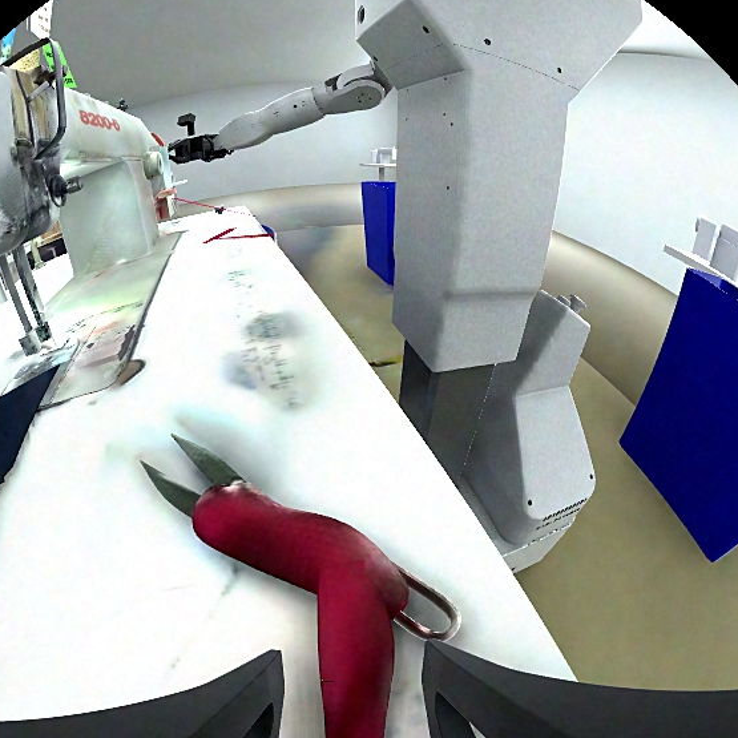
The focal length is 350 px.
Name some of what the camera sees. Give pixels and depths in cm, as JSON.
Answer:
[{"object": "red ribbon", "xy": [349, 689], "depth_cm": 6.2}, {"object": "thread snips", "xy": [266, 535], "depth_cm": 9.8}]

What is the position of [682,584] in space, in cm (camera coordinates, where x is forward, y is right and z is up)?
(66.3, 103.8, -62.7)

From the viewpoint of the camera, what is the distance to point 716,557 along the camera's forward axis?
683 millimetres

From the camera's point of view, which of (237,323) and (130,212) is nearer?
(237,323)

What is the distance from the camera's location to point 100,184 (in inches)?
14.37

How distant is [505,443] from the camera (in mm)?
639

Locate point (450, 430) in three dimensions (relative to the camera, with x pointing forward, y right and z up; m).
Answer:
(0.609, 0.144, -0.106)

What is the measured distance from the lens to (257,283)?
315mm

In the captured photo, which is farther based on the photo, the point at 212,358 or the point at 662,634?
the point at 662,634

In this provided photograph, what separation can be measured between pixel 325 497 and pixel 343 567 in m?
0.040

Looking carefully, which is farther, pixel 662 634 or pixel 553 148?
pixel 662 634

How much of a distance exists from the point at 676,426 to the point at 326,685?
4.560ft

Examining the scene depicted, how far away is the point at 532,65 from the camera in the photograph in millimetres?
269

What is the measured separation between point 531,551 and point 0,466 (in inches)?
33.77

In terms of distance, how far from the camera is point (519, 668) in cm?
7.3

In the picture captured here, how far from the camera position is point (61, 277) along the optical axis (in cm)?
45.2

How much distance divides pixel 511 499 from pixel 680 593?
2.765ft

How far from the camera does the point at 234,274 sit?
1.121 ft
